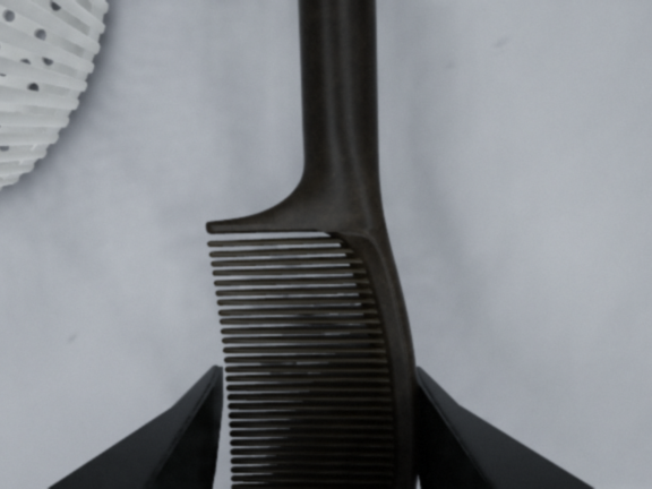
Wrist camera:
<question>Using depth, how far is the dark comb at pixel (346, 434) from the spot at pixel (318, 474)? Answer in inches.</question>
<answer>Around 0.6 in, point to point.</answer>
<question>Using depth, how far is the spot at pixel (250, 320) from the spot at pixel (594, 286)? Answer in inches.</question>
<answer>Around 5.4 in, point to point.</answer>
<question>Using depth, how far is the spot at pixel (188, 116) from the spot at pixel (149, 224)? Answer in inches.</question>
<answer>Around 1.6 in, point to point.</answer>
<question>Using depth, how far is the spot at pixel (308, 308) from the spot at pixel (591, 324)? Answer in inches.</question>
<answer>Around 5.0 in, point to point.</answer>
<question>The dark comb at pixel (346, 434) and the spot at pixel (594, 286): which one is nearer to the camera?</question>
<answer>The nearer one is the dark comb at pixel (346, 434).</answer>
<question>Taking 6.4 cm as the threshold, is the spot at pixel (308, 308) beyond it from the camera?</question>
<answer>yes</answer>
